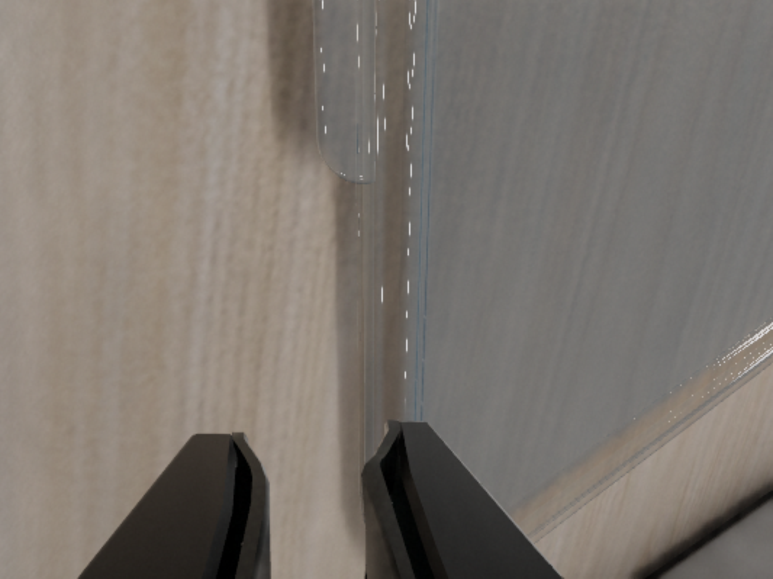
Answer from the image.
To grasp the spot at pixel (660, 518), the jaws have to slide right.
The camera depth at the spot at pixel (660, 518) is 274mm.
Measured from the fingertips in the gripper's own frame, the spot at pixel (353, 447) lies 6mm right, 47mm down and 65mm forward.
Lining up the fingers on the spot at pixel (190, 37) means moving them 14mm left and 25mm up.
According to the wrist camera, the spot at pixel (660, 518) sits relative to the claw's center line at 130mm down.
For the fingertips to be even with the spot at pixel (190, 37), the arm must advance 46mm.
